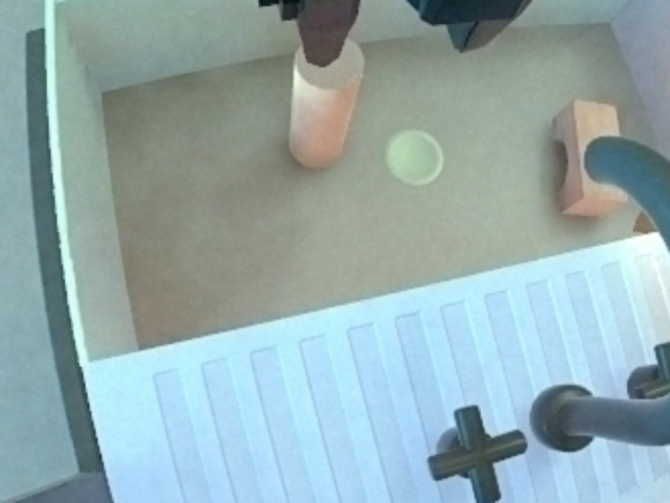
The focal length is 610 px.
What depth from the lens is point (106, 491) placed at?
0.20 meters

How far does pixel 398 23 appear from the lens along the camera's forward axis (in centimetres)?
33.8

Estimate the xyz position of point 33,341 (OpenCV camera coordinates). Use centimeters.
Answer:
(-39.1, 11.0, 72.0)

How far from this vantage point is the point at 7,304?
0.73 meters

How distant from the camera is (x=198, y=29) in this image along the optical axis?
11.75 inches

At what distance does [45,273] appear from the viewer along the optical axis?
0.21 meters

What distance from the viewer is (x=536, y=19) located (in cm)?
35.9

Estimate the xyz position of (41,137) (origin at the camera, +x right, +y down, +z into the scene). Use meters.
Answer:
(-0.119, -0.047, 0.226)

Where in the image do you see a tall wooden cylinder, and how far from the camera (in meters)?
(330,94), 0.247 meters

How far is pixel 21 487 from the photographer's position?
2.215 feet

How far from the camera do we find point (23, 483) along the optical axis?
2.220 feet
